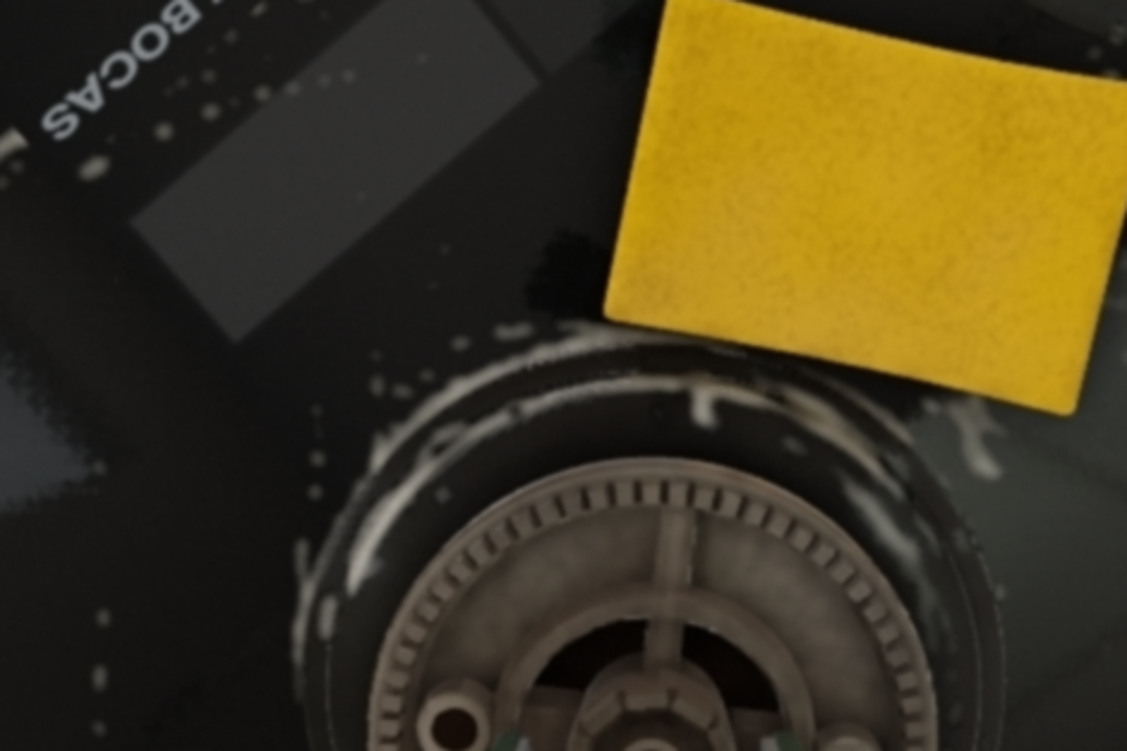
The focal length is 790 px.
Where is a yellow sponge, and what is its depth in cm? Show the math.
Location: (814, 128)
Edge pixels: (635, 150), (1114, 252)
Apparent span = √((1114 - 635)² + (252 - 150)²) = 490 px
True span ≈ 11.7 cm
Depth = focal length · true span / apparent span = 790 · 11.7 / 490 = 18.9 cm
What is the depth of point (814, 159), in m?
0.19
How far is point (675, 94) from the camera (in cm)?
18.7
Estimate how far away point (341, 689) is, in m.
0.21
